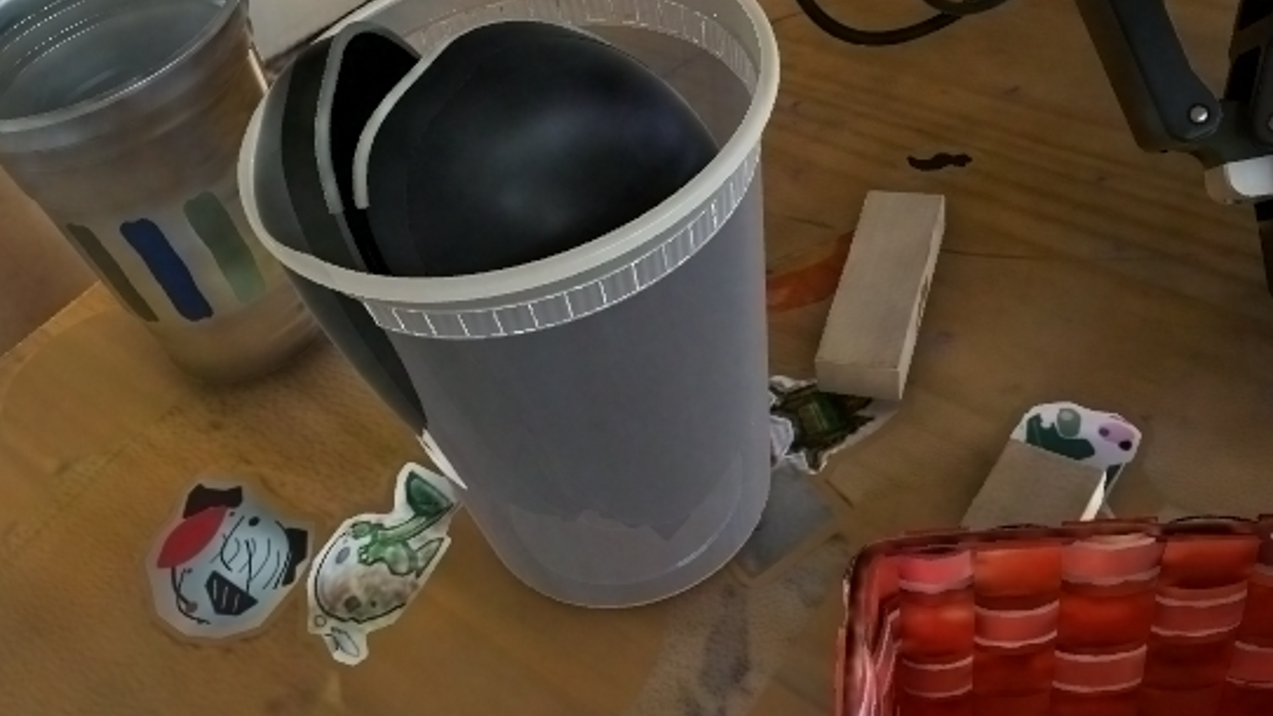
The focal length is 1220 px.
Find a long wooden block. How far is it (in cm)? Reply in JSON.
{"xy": [891, 280], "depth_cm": 36.8}
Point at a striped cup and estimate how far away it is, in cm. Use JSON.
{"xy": [90, 64], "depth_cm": 40.5}
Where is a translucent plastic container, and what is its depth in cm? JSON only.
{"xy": [586, 503], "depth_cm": 28.6}
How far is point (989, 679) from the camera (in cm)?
24.3
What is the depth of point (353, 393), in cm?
40.9
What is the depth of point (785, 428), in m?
0.358
